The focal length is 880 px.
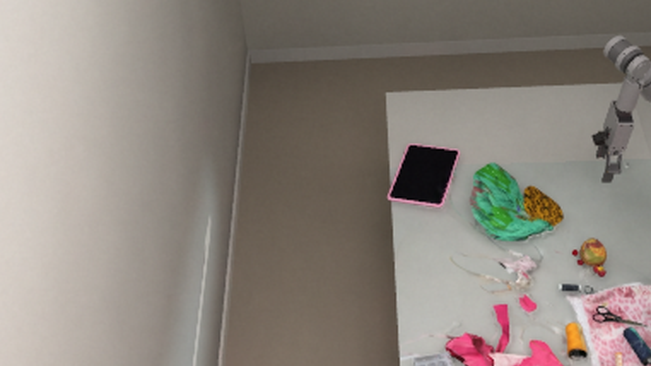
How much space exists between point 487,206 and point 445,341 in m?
0.471

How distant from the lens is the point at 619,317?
2.398 m

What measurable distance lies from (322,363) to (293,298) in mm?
315

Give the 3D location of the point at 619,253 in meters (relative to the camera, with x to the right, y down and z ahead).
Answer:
(0.834, 0.204, 2.553)

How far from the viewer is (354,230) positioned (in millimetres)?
3627

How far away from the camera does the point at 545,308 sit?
2438mm

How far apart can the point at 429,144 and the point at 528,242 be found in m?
0.484

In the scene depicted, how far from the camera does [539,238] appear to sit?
260.4 centimetres

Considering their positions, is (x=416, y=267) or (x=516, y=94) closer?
(x=416, y=267)

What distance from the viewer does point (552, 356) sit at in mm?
2318

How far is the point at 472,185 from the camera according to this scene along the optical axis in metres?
2.755

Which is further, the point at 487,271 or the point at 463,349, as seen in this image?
the point at 487,271

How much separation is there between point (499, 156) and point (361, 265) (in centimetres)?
88.3

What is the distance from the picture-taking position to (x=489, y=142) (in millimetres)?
2875

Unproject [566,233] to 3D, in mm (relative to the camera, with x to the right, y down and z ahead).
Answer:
(701, 149, 2612)

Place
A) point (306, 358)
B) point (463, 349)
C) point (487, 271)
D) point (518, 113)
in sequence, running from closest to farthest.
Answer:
point (463, 349), point (487, 271), point (518, 113), point (306, 358)

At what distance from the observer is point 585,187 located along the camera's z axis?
272.9cm
